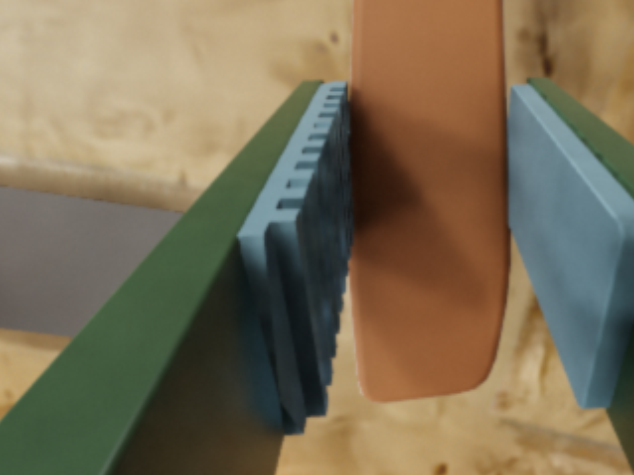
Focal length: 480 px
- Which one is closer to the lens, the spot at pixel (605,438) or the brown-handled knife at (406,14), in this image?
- the brown-handled knife at (406,14)
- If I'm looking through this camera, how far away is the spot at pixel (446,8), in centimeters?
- 6.9 centimeters
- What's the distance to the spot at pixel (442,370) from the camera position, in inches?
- 3.4 inches
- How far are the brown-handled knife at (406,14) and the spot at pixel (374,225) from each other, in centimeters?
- 3.4 centimeters
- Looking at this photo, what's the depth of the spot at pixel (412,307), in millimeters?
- 83 millimeters
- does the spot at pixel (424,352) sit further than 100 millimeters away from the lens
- nope
